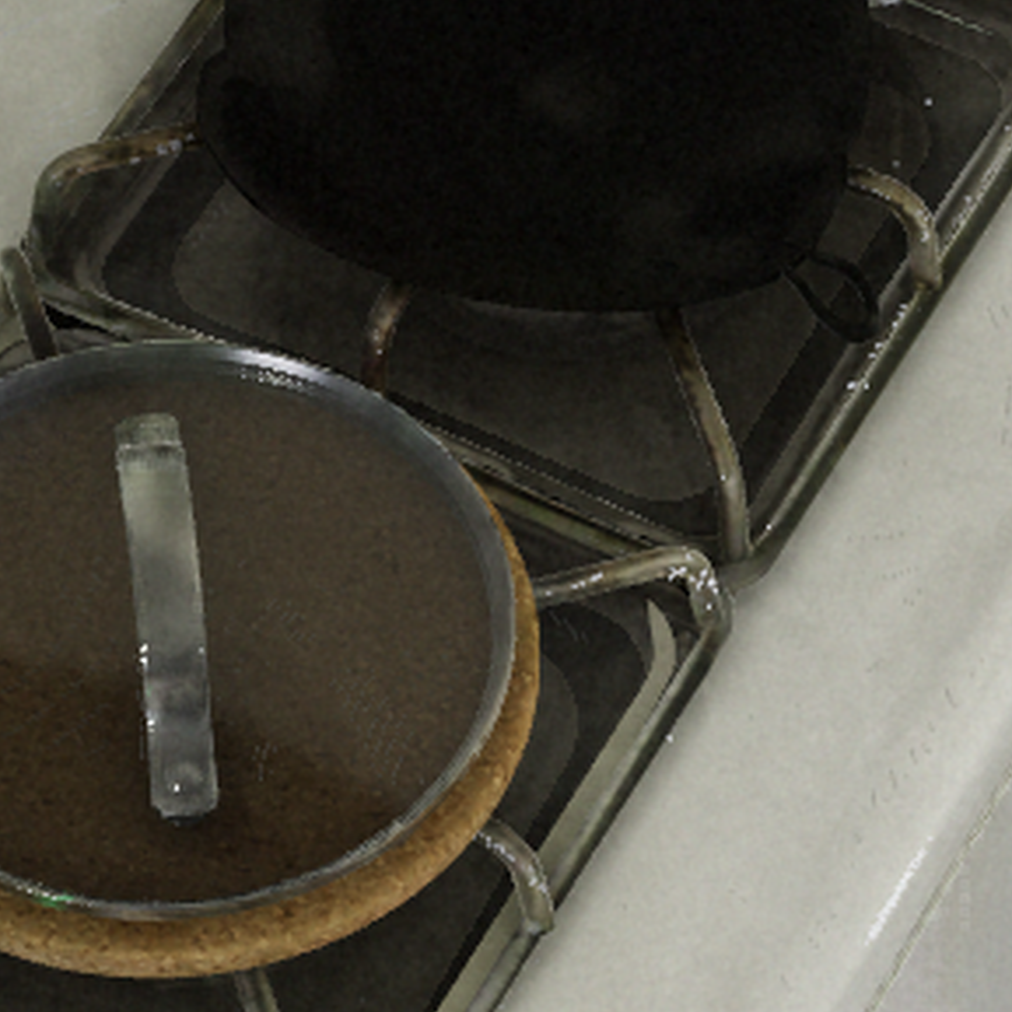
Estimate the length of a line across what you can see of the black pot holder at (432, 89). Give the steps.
Physical size ~ 16.9 cm
Edges: (224, 6), (871, 73)
Size in pixels = sqrt((871 - 224)**2 + (73 - 6)**2) = 650 px
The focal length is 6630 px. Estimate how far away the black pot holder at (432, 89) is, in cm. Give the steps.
Depth = focal length * physical size / size in pixels = 6630 * 16.9 / 650 = 172.4 cm
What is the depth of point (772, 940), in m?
1.599
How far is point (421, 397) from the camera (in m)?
1.730
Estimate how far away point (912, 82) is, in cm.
180.6
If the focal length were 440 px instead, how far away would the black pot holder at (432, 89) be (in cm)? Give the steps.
Depth = focal length * physical size / size in pixels = 440 * 16.9 / 650 = 11.4 cm
